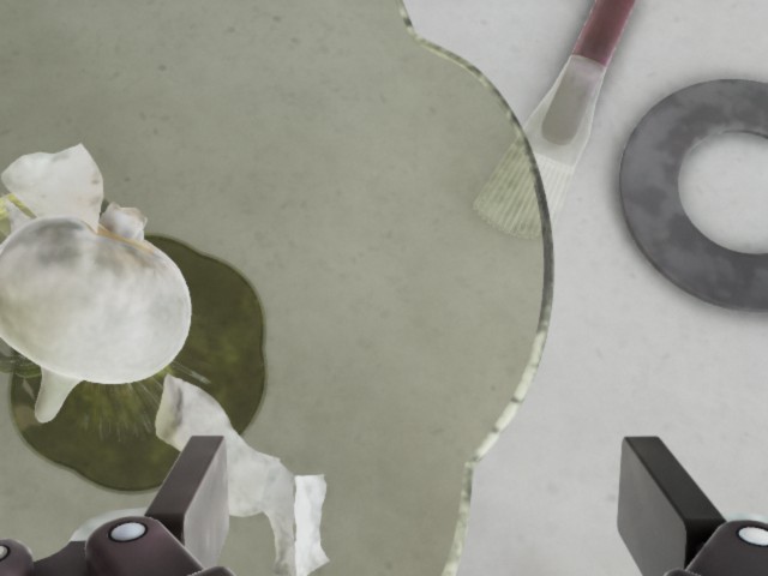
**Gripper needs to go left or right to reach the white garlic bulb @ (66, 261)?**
Left

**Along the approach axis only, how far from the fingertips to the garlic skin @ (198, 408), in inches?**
About 2.1 inches

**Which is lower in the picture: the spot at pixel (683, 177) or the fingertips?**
The fingertips

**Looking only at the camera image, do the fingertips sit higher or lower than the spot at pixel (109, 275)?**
Lower

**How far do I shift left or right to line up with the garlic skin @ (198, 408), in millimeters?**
Left by 62 millimeters

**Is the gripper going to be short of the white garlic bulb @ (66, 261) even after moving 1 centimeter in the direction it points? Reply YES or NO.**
YES

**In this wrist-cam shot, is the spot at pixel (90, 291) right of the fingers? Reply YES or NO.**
NO

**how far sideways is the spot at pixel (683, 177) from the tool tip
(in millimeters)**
Right by 128 millimeters

